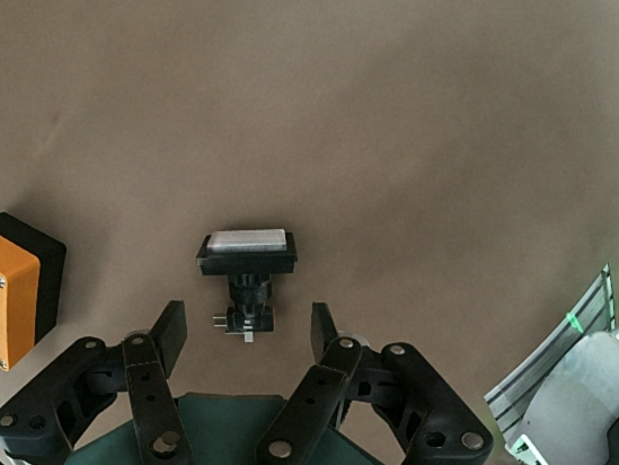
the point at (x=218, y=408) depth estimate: 8cm.
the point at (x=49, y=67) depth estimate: 14cm.
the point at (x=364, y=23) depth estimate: 17cm.
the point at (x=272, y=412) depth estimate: 8cm.
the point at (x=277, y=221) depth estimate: 19cm.
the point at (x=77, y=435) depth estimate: 7cm.
